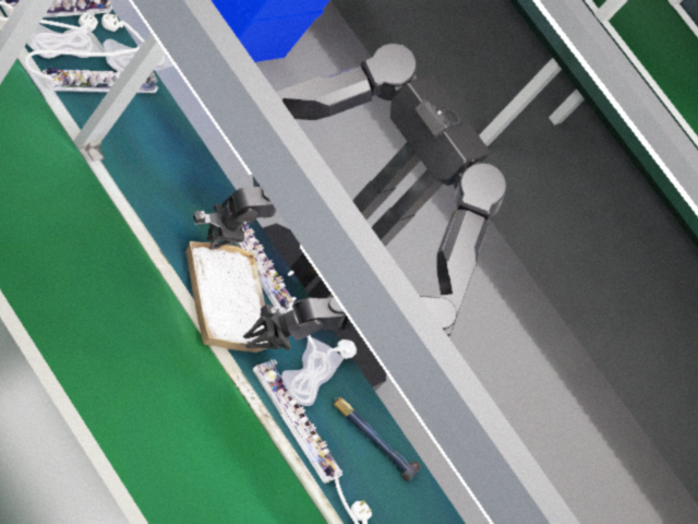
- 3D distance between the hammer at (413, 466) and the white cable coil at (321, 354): 0.37 m
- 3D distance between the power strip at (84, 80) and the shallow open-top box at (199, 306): 0.71 m
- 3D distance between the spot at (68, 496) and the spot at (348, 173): 2.60 m
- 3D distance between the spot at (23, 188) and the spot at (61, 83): 0.38 m
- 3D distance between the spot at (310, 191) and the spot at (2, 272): 1.40 m
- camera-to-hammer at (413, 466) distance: 4.51 m
